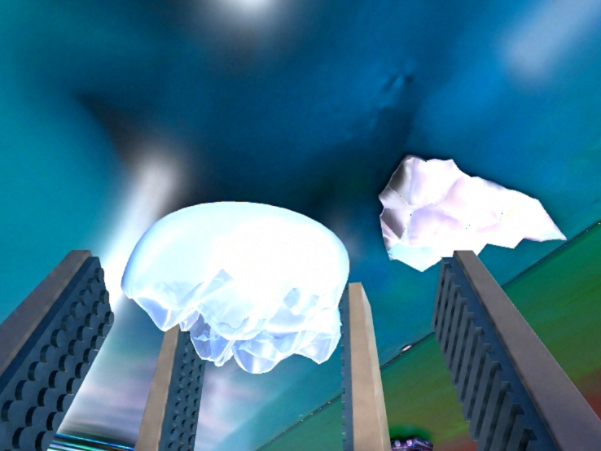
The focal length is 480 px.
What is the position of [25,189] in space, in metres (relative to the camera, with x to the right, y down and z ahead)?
(-0.127, -0.017, 0.223)

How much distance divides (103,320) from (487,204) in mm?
157

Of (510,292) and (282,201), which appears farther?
(510,292)

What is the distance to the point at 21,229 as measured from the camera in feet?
0.80

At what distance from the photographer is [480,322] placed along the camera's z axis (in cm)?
8.6

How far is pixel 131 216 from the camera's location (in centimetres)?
23.5

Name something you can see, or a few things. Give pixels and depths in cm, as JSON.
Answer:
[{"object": "crumpled plastic wrap", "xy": [254, 258], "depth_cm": 12.5}]

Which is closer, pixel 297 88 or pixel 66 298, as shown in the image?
pixel 66 298

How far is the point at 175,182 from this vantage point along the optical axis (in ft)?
0.71

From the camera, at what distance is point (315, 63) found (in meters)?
0.17

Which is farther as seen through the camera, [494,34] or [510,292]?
[510,292]

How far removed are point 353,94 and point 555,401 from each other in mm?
136

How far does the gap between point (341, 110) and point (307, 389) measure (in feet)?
0.83

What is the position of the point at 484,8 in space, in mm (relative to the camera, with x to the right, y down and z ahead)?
(60, -71, 157)

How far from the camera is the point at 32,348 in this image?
3.17 inches

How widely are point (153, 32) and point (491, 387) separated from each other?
151mm

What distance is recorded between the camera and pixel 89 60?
17.5 cm

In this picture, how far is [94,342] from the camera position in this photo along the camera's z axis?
103 mm
